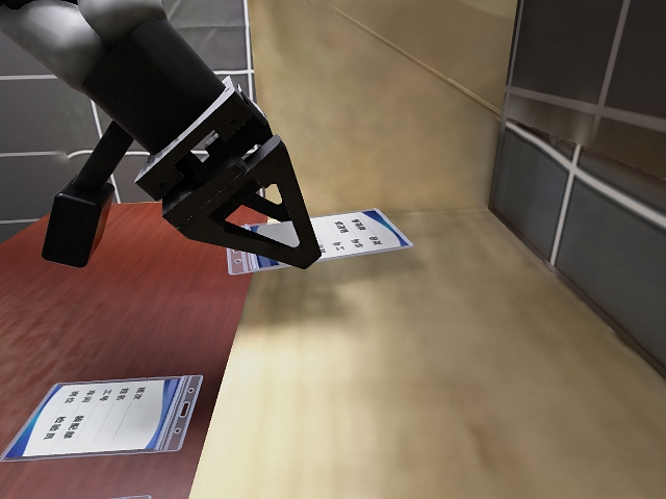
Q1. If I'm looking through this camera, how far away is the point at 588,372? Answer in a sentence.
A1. The point at 588,372 lies at roughly 0.189 m from the camera.

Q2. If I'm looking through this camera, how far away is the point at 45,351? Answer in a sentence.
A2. The point at 45,351 lies at roughly 0.374 m from the camera.

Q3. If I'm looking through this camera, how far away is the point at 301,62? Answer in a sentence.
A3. The point at 301,62 lies at roughly 0.319 m from the camera.

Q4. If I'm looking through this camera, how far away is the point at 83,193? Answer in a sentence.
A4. The point at 83,193 lies at roughly 0.230 m from the camera.

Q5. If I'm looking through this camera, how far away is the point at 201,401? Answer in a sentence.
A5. The point at 201,401 lies at roughly 0.317 m from the camera.

